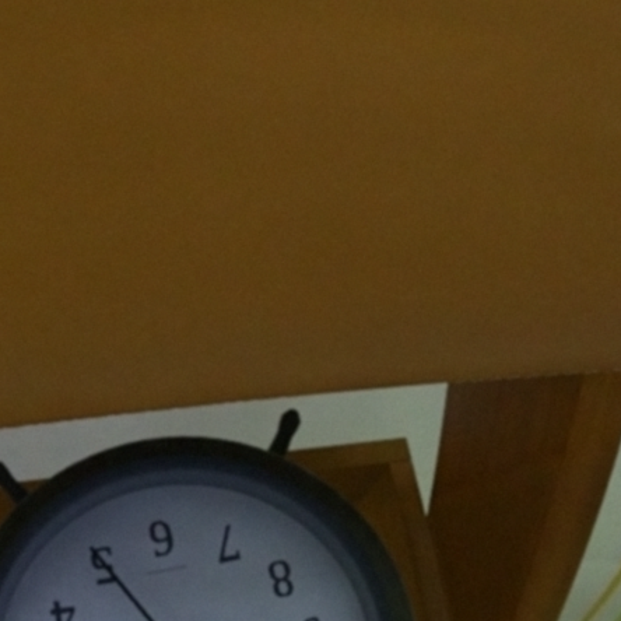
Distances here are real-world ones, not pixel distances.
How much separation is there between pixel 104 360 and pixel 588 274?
3.7 cm

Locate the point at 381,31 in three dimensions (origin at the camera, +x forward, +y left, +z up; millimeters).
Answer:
(42, -5, 19)

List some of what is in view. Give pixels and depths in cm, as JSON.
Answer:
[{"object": "black round alarm clock", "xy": [192, 575], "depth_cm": 10.7}]

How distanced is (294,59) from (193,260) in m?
0.01

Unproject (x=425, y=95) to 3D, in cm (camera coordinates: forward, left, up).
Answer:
(4.4, -0.8, 1.5)

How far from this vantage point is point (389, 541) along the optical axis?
17.7 cm

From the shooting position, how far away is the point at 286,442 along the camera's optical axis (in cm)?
13.0

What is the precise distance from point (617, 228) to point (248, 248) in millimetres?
30

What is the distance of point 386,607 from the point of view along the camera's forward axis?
0.11 m

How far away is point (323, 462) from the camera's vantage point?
172mm

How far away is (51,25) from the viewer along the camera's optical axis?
0.120ft

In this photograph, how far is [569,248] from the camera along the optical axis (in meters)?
0.05

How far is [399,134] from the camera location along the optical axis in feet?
0.14

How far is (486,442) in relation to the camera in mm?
141
